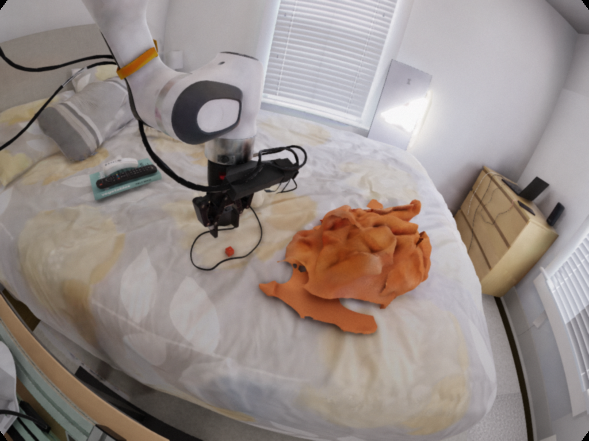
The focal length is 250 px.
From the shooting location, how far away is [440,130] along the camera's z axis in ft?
5.527

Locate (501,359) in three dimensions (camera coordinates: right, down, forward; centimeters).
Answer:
(141.7, 94.9, 109.6)

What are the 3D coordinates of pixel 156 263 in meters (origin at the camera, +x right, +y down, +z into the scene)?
(-0.316, 0.098, 0.506)

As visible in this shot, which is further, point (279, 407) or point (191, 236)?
point (191, 236)

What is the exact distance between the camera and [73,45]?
76.7 cm

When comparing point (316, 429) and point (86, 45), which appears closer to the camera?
point (316, 429)

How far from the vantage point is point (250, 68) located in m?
0.305

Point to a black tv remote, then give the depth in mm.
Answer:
(104,183), 602 mm

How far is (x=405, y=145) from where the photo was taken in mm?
1723

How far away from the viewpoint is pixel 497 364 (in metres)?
1.062

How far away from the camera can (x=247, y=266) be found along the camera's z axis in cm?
55.5

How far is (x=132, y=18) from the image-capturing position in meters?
0.186

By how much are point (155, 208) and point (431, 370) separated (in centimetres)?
79.3

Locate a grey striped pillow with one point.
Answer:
[88,126]

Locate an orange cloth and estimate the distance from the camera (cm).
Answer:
(336, 269), 46.1 cm

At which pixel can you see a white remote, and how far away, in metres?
(115, 166), 0.676 metres

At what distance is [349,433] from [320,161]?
103.3 cm

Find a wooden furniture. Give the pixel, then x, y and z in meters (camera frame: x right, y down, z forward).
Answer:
[497, 250], at (1.484, 0.217, 1.398)

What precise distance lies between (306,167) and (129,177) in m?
0.673

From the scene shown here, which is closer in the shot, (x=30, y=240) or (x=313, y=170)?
(x=30, y=240)

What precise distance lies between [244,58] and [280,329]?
471 millimetres

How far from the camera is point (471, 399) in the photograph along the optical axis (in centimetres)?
36.4
